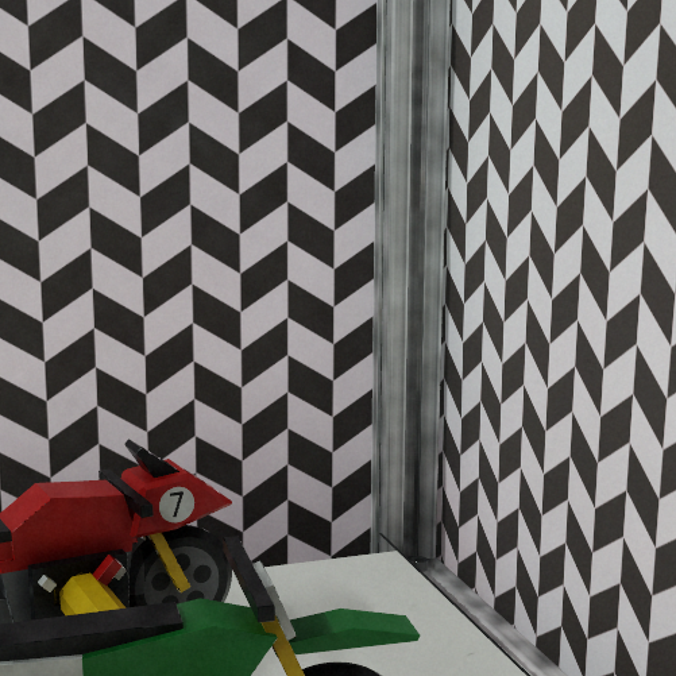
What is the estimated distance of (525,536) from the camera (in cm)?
66.6

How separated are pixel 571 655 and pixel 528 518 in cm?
7.0

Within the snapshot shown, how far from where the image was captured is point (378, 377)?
76.0cm

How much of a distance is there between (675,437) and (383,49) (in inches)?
11.22

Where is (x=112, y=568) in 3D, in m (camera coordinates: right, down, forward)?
(-0.087, 0.089, 0.545)

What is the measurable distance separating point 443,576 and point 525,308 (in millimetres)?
169

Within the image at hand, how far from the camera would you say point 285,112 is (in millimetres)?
729

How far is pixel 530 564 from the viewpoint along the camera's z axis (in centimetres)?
66.2

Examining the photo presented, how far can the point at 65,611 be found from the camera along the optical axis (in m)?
0.54

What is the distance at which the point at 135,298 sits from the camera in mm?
724

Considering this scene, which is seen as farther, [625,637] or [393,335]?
[393,335]

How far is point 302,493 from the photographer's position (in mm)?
774

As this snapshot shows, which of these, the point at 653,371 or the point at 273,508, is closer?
the point at 653,371

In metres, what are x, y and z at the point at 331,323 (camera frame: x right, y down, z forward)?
(-0.003, -0.008, 0.759)

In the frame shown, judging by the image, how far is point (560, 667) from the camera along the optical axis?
636 millimetres

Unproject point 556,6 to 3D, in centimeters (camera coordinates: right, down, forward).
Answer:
(9.3, -14.0, 61.0)

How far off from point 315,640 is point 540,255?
26.3cm

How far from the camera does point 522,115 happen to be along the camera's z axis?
64.6cm

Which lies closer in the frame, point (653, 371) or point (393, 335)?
point (653, 371)

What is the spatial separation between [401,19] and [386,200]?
0.290 ft

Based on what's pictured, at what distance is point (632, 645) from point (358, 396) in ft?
0.81
